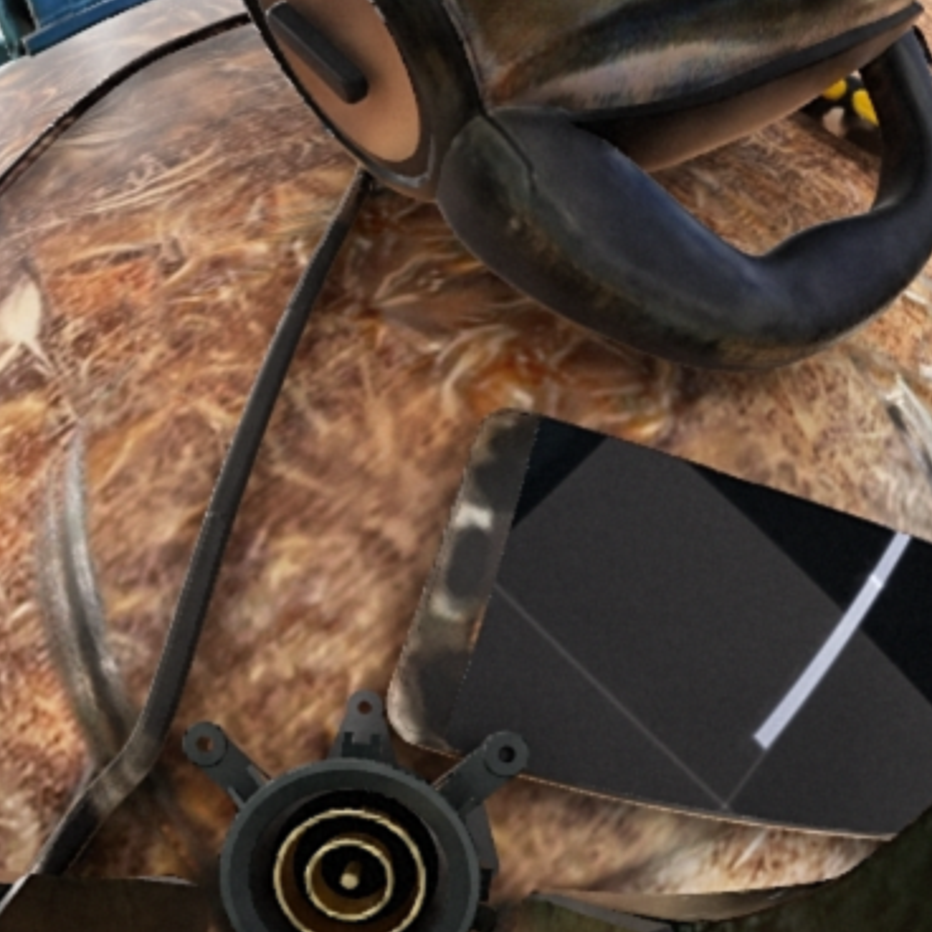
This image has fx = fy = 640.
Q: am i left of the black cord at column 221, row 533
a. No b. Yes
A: a. No
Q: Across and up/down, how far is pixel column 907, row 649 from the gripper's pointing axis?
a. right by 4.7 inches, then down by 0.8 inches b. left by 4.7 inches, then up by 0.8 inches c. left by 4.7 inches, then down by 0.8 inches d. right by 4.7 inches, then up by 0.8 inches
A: d. right by 4.7 inches, then up by 0.8 inches
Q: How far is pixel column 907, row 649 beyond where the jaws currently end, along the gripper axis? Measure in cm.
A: 2.5 centimetres.
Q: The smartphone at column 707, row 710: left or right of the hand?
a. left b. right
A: b. right
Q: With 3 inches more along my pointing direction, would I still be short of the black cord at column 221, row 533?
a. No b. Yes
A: a. No
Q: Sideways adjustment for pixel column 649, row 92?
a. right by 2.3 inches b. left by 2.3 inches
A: a. right by 2.3 inches
